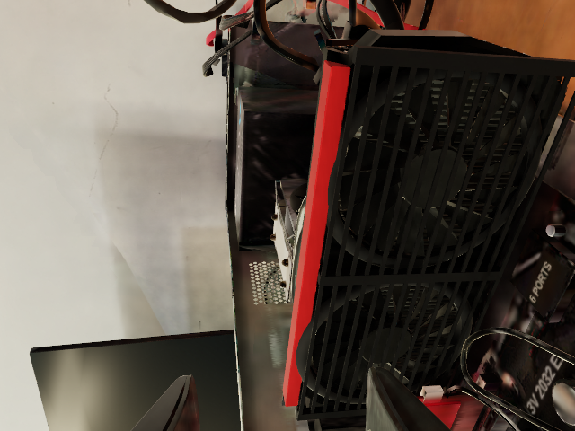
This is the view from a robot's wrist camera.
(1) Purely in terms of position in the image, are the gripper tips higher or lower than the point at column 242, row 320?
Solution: In the image, the gripper tips appear lower than the point at column 242, row 320.
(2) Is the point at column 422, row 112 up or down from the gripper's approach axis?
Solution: The gripper should go up.
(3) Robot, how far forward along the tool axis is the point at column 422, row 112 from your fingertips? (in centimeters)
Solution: About 10.6 cm along the axis.
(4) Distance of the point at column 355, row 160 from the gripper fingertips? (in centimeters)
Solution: About 12.0 cm straight-line.
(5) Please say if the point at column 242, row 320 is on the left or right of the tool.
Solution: Left, judging by the image.
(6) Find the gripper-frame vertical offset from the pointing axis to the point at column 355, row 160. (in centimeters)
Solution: You'd move 2.0 cm up.
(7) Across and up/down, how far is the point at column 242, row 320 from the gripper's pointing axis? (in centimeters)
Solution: Shift 2.8 cm left and 17.5 cm down.
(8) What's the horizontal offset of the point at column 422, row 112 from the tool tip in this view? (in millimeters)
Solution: Looks like 62 mm right.
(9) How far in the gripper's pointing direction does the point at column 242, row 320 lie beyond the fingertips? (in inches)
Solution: Around 10.2 in forward.
